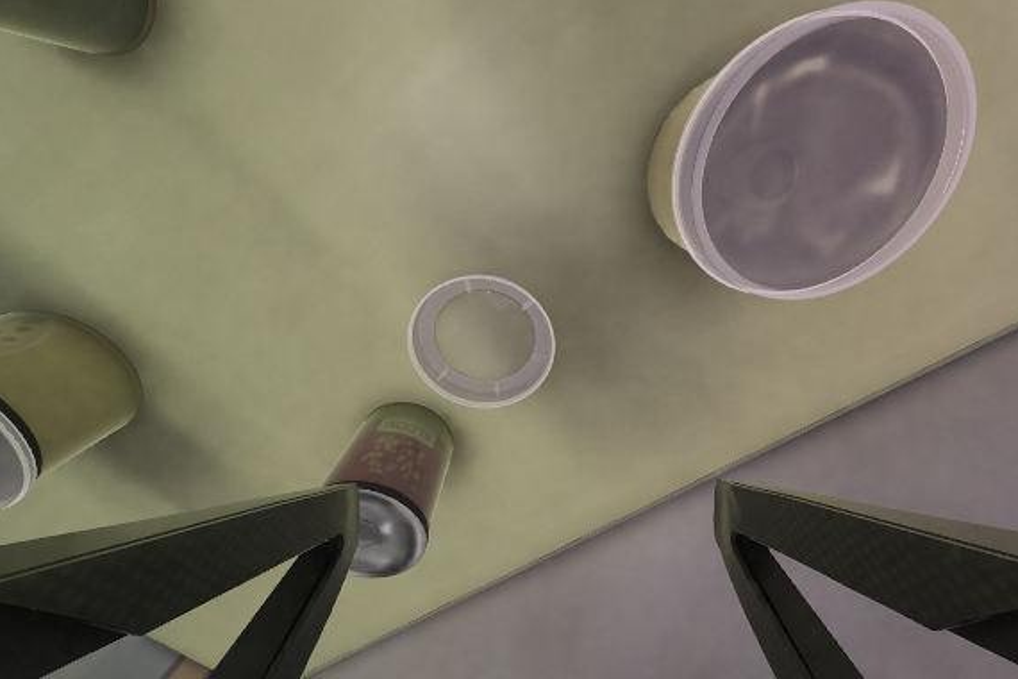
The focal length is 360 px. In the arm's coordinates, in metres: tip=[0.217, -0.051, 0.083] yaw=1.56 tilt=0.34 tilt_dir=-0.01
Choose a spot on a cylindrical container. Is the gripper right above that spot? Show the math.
Cylindrical container: at (75, 370)
Where the gripper would land: (539, 322)
Error right in the image ≈ -0.224 m
Error up in the image ≈ -0.017 m
Image right, in the arm's axes = (cos(yaw), sin(yaw)) = (cos(1.56), sin(1.56)) = (0.011, 1.000)
Image up, in the arm's axes = (-sin(yaw), cos(yaw)) = (-1.000, 0.011)
Move = error right × image right + error up × image up = -0.224 × (0.011, 1.000) + (-0.017) × (-1.000, 0.011) = (0.015, -0.224) m
New position = tip + move = (0.217, -0.051) + (0.015, -0.224) = (0.232, -0.275) m
Length of the move = √(0.015² + (-0.224)²) = 0.225 m
Lined up (within 0.02 m)? 0.225 ≥ 0.02, so no
